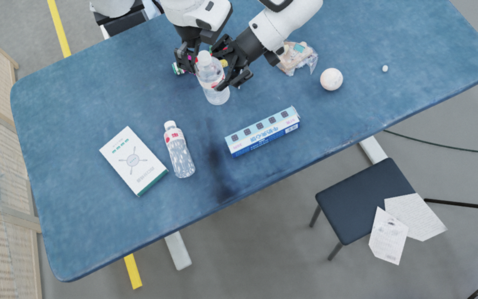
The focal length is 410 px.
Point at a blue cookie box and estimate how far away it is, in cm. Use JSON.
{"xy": [252, 138], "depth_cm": 112.5}
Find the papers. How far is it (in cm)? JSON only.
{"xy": [388, 243], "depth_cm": 127.9}
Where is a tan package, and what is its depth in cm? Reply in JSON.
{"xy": [308, 57], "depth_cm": 122.4}
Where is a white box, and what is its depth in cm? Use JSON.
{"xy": [134, 153], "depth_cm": 117.4}
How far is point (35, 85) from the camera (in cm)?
134.2
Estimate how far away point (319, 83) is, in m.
1.21
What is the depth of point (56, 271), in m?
1.10
